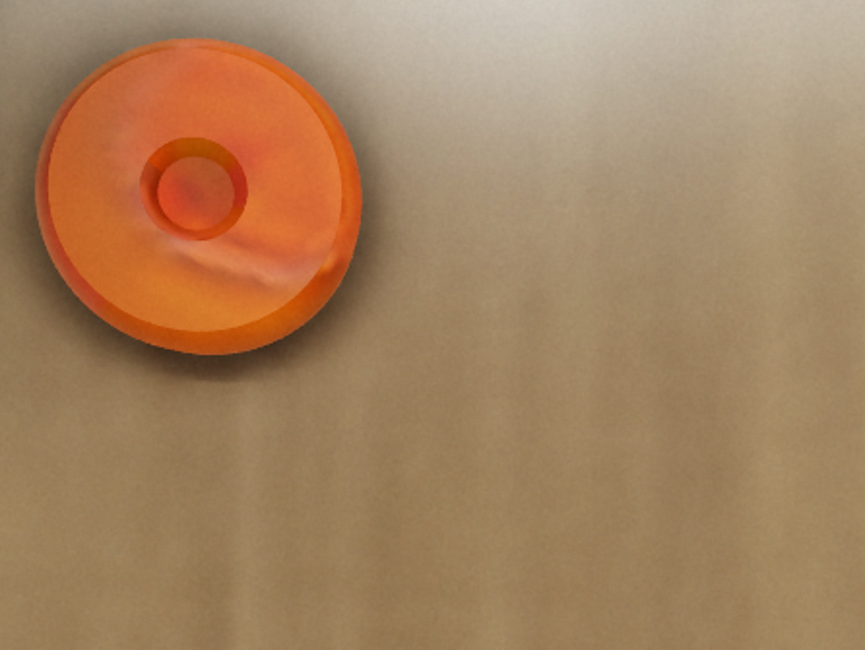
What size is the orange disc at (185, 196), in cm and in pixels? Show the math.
True span ≈ 3.9 cm
Edge pixels: (35, 196), (360, 196)
Span in pixels = 360 − 35 = 325 px
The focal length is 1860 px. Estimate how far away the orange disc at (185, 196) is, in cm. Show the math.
Distance = focal length × true span / span in pixels = 1860 × 3.9 / 325 = 22.3 cm
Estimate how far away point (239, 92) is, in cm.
22.5
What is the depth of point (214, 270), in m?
0.222
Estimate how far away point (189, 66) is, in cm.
22.5
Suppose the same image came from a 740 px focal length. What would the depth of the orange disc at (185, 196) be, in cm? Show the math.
Distance = focal length × true span / span in pixels = 740 × 3.9 / 325 = 8.9 cm
